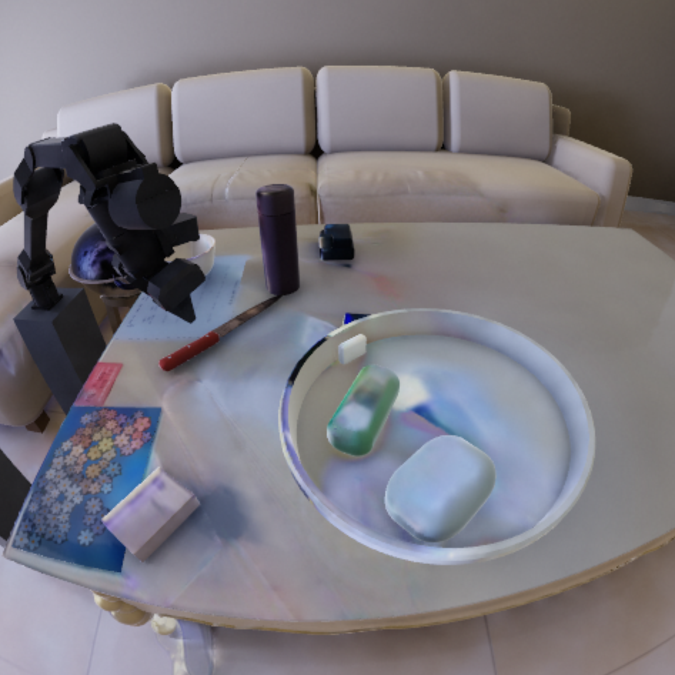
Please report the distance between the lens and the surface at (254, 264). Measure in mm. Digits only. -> 776
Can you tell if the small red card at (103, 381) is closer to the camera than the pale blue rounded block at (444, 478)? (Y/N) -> N.
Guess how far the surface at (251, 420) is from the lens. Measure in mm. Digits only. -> 460
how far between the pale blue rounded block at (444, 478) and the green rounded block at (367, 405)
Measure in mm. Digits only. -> 101
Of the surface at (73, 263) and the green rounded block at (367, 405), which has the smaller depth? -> green rounded block at (367, 405)
